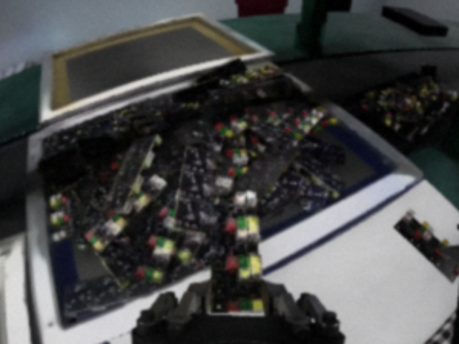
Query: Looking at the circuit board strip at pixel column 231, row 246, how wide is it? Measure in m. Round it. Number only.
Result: 0.04
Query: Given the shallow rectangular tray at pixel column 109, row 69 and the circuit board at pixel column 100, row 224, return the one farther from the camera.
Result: shallow rectangular tray
